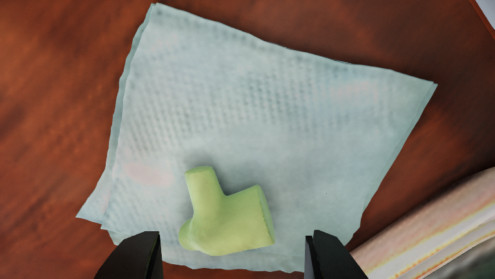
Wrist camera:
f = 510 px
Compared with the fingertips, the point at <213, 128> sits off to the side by 0.8 cm to the left.
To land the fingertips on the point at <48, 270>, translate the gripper 9.0 cm to the left, 3.6 cm down and 4.6 cm forward.
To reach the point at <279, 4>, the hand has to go right.
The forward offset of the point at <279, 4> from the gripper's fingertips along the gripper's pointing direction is 1.3 cm.
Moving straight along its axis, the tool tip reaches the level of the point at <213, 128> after 2.0 cm.
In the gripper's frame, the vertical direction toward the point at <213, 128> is up.
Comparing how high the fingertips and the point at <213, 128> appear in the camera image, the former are lower.
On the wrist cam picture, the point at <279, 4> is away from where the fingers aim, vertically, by 8.9 cm up.
